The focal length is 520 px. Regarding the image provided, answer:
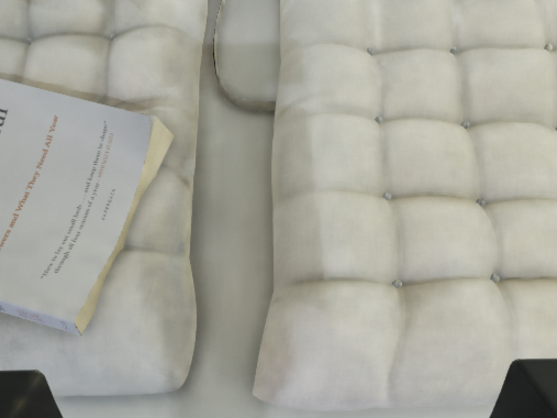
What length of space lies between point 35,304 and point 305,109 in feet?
0.74

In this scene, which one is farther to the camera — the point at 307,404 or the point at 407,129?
the point at 407,129

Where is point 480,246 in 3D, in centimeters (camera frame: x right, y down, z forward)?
(13.1, 2.5, 33.6)

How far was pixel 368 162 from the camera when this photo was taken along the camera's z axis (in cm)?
36.8

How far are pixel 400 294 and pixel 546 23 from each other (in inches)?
10.30

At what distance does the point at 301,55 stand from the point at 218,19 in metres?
0.12

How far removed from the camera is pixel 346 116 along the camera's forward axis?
15.22 inches

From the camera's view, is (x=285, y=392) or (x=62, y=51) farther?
(x=62, y=51)

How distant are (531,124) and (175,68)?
270mm

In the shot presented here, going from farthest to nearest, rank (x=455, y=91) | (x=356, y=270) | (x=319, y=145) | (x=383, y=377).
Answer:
(x=455, y=91), (x=319, y=145), (x=356, y=270), (x=383, y=377)

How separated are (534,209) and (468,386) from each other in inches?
5.04

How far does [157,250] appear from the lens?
1.120ft

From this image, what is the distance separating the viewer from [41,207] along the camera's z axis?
33.5 cm

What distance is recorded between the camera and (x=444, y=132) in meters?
0.38

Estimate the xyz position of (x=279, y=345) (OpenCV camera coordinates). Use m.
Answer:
(0.001, 0.084, 0.316)

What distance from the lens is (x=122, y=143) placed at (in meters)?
0.34

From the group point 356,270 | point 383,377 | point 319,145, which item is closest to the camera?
point 383,377

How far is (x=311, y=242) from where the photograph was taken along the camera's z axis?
342 mm

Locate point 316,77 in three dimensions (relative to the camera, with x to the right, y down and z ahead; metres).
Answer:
(0.029, -0.099, 0.400)

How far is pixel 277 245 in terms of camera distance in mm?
362

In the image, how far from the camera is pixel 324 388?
30.7cm

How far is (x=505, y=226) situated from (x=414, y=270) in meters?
0.07

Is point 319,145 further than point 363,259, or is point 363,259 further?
point 319,145
